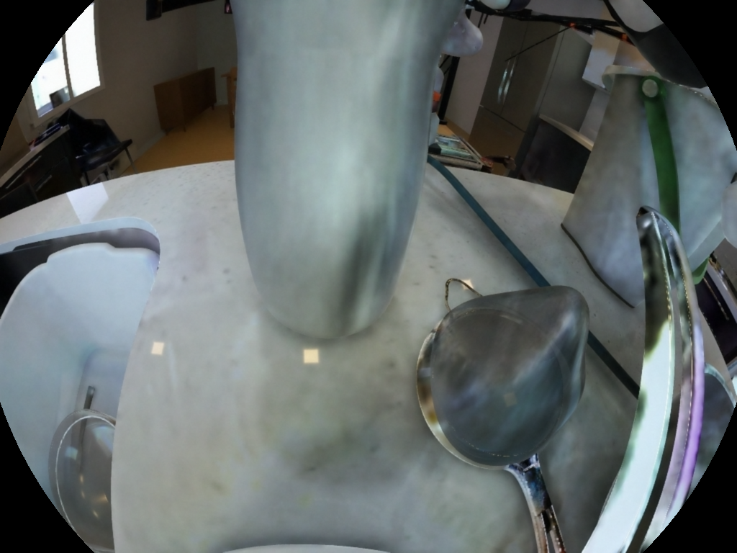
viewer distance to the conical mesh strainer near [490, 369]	105mm
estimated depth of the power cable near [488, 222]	218mm
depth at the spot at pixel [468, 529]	80mm
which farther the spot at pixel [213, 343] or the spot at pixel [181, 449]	The spot at pixel [213, 343]
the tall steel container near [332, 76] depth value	53mm
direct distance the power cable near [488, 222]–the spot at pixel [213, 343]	228mm
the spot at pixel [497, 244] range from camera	222mm
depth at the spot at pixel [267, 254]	96mm
